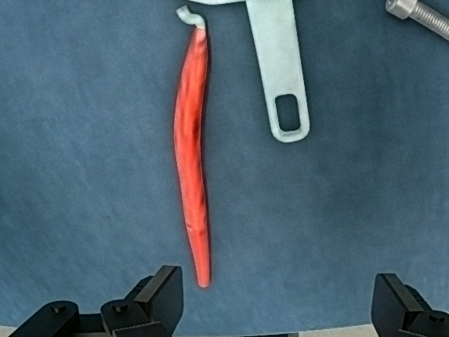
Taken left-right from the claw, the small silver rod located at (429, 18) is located 2.9 inches right.
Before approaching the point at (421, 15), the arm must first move 2.7 inches right and 4.8 inches up.
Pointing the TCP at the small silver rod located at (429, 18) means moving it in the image up.
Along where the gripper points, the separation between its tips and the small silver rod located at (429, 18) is 1.2 inches.
